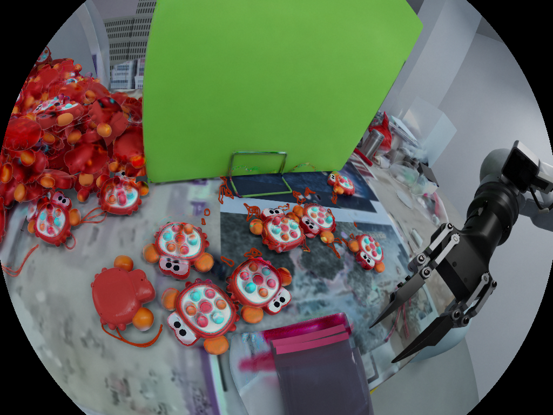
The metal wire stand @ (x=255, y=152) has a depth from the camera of 0.427 m.
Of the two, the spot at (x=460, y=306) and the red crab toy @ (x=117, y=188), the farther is the red crab toy @ (x=117, y=188).
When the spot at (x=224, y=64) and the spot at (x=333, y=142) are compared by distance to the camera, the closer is the spot at (x=224, y=64).
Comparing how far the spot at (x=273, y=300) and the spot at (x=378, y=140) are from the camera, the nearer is the spot at (x=273, y=300).
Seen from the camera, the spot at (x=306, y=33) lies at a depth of 0.252 m.
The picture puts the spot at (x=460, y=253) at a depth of 0.118 m.
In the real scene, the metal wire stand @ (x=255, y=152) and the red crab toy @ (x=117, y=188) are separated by 0.303 m, point to point.
